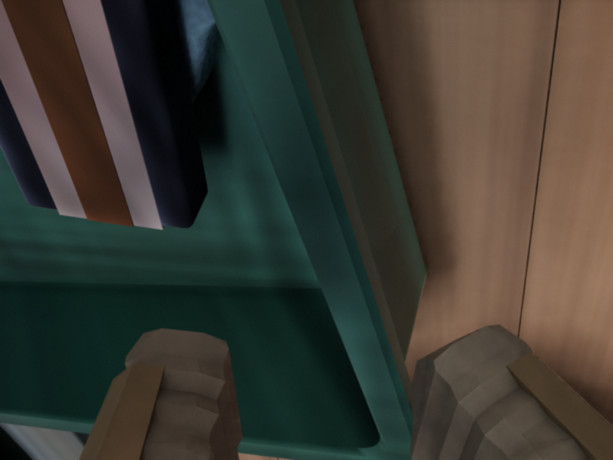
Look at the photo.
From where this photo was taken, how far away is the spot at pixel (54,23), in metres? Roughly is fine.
0.17
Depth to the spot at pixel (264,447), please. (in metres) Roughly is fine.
0.25
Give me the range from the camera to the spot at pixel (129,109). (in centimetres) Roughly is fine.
18
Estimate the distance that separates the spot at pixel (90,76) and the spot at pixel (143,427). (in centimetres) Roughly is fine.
12
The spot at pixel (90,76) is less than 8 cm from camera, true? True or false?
false
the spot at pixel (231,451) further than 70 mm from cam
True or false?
true
